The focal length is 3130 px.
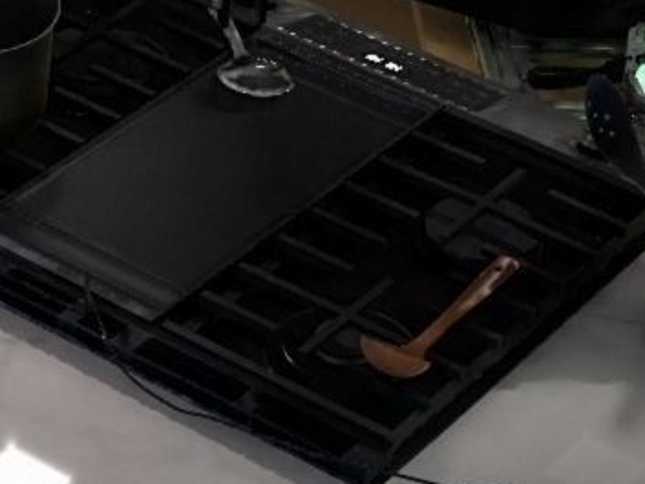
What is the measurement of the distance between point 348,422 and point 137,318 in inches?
9.28

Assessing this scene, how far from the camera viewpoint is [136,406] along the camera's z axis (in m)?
2.841

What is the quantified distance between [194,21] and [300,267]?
0.422 m

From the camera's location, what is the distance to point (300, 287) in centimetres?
303.9

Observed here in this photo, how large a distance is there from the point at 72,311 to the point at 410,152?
0.456 metres

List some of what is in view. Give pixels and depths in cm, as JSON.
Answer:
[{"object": "black slotted spoon", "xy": [613, 105], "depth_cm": 274.6}, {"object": "stove grate", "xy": [430, 408], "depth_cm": 283.8}, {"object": "silver serving spoon", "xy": [271, 83], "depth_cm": 323.7}, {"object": "griddle plate", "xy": [209, 174], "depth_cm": 310.4}]

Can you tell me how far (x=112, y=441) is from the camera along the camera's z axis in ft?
9.184

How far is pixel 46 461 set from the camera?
2.770m

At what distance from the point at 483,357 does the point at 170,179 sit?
39.1 cm

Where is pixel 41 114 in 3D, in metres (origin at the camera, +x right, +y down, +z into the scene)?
(-0.281, -0.128, 3.124)

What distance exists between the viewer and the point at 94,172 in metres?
3.091

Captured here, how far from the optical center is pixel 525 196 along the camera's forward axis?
10.459ft

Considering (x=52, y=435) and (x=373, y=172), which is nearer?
(x=52, y=435)

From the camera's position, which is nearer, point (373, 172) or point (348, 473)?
point (348, 473)

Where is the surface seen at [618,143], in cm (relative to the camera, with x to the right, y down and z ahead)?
(26.0, -8.7, 276.3)

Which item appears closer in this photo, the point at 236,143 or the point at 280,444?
the point at 280,444

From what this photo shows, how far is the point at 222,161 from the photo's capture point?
3124mm

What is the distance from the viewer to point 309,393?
282.3 cm
